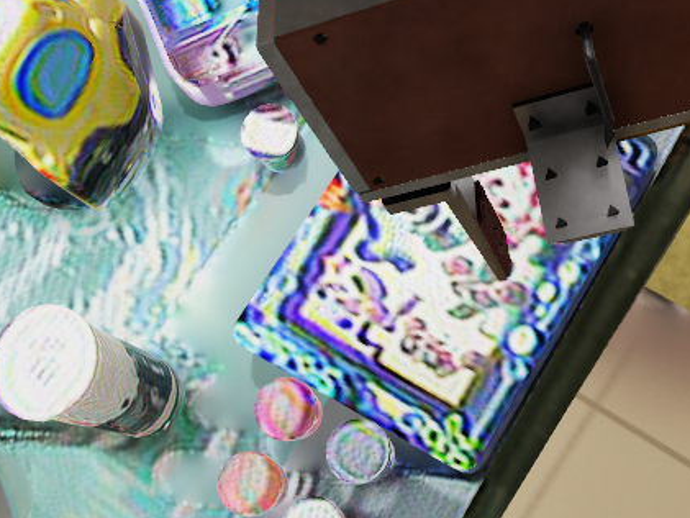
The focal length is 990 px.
[INFO] measured depth of the yellow rounded block near [63, 112] (cm): 56.1
[INFO] measured depth of the white-capped paint bottle near [151, 413] (cm): 52.6
[INFO] closer to camera (the surface at [507, 138] vs the surface at [197, 109]): surface at [507, 138]
[INFO] farther from lens, the surface at [574, 46] or the surface at [117, 258]: surface at [117, 258]
[INFO] the small paint pot near [272, 133] depth value (cm): 56.0
[INFO] nearer to lens (the surface at [438, 399] / the surface at [302, 5]): surface at [302, 5]
